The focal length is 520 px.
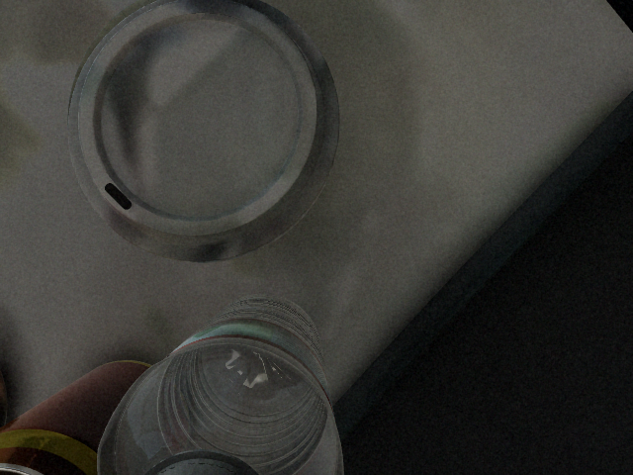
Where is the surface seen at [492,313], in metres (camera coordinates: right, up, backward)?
(0.097, -0.042, -0.284)

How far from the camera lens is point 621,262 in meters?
0.286

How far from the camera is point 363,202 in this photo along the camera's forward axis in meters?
0.286

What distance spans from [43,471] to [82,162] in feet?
0.327

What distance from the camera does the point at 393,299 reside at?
11.25 inches

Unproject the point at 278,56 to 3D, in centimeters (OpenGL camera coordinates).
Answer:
(-1.2, 5.6, -16.1)

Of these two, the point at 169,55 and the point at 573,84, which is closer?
the point at 169,55

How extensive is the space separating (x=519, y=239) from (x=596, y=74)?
0.367ft

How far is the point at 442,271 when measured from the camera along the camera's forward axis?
287mm

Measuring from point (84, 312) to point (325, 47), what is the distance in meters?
0.197

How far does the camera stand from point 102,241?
11.08 inches

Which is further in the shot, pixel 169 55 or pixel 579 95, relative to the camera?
pixel 579 95

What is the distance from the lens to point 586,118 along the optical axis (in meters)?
0.290

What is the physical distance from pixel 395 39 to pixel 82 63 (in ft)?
0.580

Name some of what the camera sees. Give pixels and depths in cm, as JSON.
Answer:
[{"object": "disposable coffee cup", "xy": [119, 17], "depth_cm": 17.0}]

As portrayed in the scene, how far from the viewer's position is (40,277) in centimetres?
28.0

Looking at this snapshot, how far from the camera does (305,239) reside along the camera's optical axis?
28.5 cm
